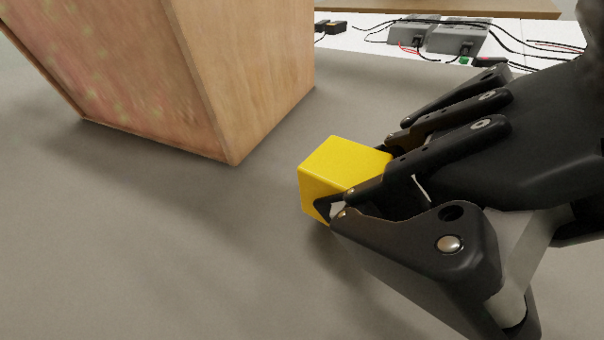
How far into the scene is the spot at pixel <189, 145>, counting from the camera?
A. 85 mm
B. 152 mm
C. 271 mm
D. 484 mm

C

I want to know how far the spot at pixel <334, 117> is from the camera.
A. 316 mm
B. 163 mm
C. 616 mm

A

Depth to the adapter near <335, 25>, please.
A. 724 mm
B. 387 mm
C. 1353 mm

A

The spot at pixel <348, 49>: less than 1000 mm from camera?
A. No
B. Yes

B

